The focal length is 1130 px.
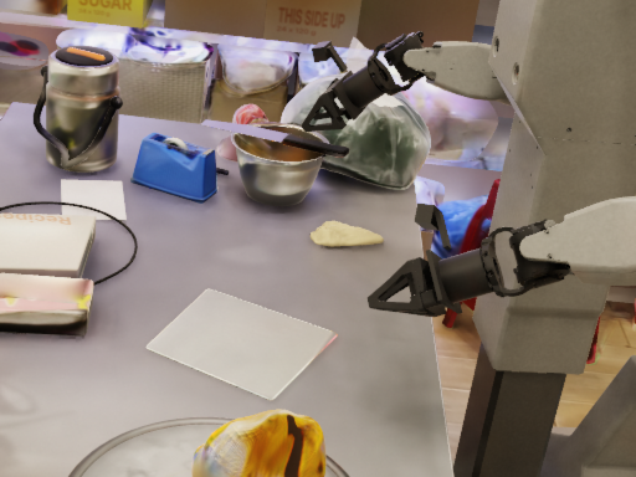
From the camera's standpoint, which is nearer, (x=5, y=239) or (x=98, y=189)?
(x=5, y=239)

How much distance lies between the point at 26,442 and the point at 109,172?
2.597ft

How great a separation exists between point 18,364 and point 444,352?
72.41 inches

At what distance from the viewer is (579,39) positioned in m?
1.574

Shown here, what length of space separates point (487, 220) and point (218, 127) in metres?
1.269

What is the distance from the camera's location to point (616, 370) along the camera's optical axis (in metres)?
3.206

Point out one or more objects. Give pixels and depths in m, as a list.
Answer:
- beige cloth (340, 235): 1.923 m
- white paper (107, 201): 1.955 m
- metal canister (82, 72): 1.960 m
- black handled cleaver (298, 143): 1.992 m
- pale grey board (250, 338): 1.625 m
- blue tape dispenser (196, 164): 1.976 m

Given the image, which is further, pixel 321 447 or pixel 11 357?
pixel 11 357

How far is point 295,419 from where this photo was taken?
1128 mm

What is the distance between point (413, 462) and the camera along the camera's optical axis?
1423 mm

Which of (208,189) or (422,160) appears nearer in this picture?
(208,189)

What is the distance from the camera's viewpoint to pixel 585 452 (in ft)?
6.610

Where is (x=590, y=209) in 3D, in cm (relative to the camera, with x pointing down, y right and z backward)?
(-3.4, 32.1, -133.5)

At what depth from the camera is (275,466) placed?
1.125 meters

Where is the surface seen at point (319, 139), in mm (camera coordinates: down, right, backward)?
(-179, 3, -2058)

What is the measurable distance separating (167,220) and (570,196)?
2.218 feet

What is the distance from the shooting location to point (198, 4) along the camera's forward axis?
2984 millimetres

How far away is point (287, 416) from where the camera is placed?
1120 mm
